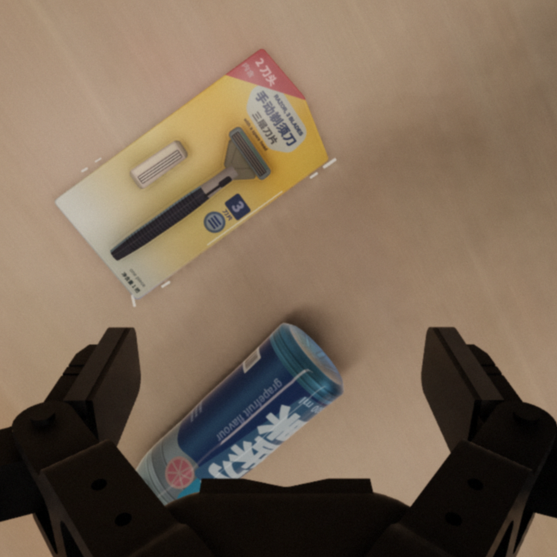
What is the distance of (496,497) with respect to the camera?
0.082 m

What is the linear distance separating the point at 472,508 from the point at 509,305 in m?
0.375

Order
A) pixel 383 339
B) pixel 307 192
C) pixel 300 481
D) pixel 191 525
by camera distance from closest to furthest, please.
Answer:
pixel 191 525 < pixel 307 192 < pixel 383 339 < pixel 300 481

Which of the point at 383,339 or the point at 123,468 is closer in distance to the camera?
the point at 123,468

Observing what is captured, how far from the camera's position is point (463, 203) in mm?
393

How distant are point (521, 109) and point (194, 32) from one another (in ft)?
0.798

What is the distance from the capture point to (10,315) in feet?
1.255

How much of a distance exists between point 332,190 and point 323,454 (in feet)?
0.734

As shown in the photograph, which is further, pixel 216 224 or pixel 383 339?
pixel 383 339

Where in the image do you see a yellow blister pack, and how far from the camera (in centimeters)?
[247, 150], 35.4 centimeters

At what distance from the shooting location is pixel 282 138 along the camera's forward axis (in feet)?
1.198

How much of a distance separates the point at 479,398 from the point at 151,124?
0.308m

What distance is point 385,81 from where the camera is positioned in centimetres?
36.4

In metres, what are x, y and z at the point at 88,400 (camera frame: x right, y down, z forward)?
(-0.042, 0.027, 0.114)

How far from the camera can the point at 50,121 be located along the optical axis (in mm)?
350

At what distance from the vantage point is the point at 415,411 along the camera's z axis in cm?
43.7

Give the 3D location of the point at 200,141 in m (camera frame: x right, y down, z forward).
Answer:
(-0.056, -0.098, 0.360)

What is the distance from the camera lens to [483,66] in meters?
0.368
